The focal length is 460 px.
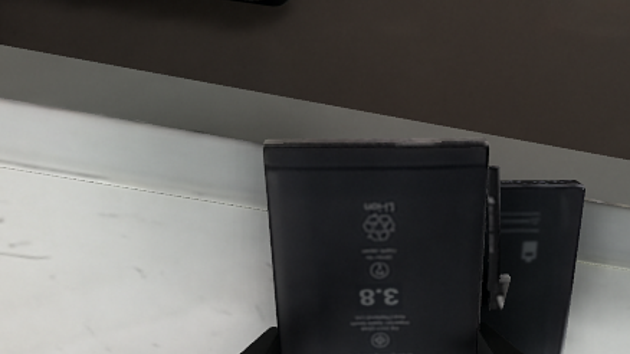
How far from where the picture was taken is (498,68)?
79.9 centimetres

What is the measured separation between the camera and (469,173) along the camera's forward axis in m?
0.085

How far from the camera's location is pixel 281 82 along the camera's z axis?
0.864 m

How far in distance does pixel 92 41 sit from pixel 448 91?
65.5 centimetres

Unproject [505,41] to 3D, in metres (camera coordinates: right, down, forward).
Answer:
(0.360, -0.255, 0.778)

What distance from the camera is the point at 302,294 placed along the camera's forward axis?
100mm

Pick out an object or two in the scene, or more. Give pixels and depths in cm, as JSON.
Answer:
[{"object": "black rectangular battery", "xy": [354, 271], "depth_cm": 9.6}]

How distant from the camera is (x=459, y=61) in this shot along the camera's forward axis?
0.804 meters

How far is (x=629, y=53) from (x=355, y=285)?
917mm

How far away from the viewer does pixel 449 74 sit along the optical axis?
32.10 inches

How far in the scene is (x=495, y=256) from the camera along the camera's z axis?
92 millimetres

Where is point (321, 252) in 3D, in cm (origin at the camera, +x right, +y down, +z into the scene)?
(0.3, 1.4, 9.5)

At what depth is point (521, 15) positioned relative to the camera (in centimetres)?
75.7
